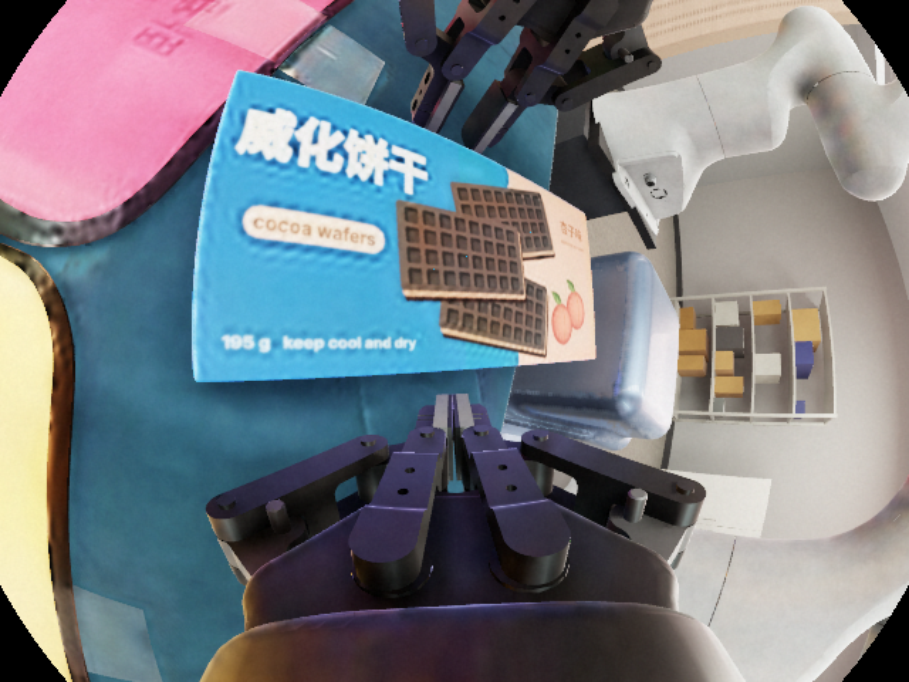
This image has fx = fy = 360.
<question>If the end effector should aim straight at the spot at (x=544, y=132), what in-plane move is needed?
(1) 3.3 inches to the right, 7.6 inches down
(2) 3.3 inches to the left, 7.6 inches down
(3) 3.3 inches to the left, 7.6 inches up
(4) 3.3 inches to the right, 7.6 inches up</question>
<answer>(4)</answer>
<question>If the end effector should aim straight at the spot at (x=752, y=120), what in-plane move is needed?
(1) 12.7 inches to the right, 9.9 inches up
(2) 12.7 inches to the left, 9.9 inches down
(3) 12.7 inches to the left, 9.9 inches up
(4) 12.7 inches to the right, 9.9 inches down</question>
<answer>(1)</answer>
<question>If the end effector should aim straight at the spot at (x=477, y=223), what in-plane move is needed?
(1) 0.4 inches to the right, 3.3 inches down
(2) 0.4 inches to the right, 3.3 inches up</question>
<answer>(2)</answer>
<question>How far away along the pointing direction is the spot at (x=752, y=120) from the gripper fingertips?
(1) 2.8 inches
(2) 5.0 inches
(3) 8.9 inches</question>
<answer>(2)</answer>
